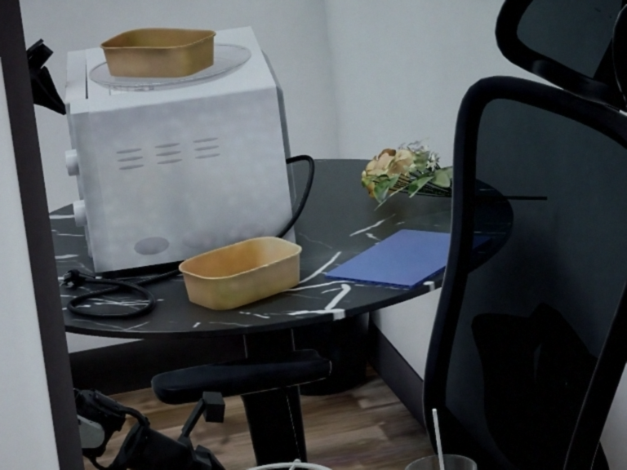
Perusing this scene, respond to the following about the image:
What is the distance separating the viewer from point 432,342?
2905 mm

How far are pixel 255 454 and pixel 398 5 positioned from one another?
4.200 ft

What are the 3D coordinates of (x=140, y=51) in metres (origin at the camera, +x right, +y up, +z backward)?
(-0.253, 0.268, -3.164)

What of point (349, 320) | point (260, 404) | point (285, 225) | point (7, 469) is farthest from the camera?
point (349, 320)

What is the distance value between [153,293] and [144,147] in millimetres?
209

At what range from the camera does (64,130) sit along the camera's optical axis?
4483mm

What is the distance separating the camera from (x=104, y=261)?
3125 millimetres

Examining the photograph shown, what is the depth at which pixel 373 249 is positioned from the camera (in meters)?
3.14

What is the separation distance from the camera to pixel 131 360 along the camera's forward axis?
465.2 centimetres

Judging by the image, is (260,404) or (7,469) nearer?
(7,469)

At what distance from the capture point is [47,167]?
4.50m

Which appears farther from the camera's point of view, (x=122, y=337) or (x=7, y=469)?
(x=122, y=337)

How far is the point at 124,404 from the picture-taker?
15.107 ft

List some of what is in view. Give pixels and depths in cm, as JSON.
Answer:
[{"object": "blue folder", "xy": [397, 269], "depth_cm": 303.7}, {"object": "black power cord", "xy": [75, 274], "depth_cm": 313.0}, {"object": "glass turntable plate", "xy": [225, 52], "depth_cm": 328.2}, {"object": "tan container", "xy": [238, 263], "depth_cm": 308.7}]

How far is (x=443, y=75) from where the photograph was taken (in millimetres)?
3768

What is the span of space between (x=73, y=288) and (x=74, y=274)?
20mm

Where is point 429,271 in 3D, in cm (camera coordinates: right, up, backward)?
(16.1, -5.1, -301.6)

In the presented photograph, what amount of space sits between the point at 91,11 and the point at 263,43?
37.0cm
